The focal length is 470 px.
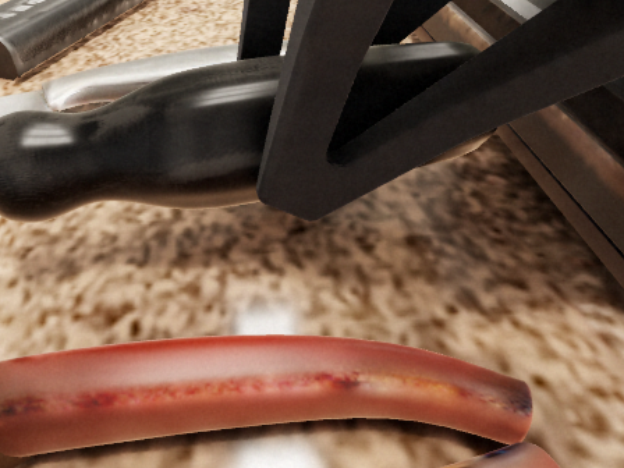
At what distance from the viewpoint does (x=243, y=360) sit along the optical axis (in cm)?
7.7

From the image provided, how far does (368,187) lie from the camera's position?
0.314 ft

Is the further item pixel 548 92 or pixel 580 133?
pixel 580 133

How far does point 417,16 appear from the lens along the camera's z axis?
120 mm

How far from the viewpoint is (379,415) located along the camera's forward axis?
8.6cm

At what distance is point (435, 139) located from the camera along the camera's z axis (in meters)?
0.09

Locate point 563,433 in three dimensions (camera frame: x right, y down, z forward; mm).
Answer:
(38, 32, 95)

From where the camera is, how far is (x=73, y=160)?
85mm

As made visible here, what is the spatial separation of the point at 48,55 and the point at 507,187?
189mm

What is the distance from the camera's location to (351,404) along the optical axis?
0.08 m

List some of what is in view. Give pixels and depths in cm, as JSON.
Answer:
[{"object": "black handled screwdriver", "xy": [216, 159], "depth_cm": 8.9}, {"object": "black laptop battery", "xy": [7, 43], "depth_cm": 16.4}]

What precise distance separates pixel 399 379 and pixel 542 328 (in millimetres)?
42

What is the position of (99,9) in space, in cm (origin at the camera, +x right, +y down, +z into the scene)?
(-11.0, -11.6, 21.0)

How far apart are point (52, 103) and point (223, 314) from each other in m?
0.11

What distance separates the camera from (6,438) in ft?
0.22

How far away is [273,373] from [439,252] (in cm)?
6.0

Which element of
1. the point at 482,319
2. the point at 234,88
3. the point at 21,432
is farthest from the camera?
the point at 482,319

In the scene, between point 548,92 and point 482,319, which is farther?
point 482,319
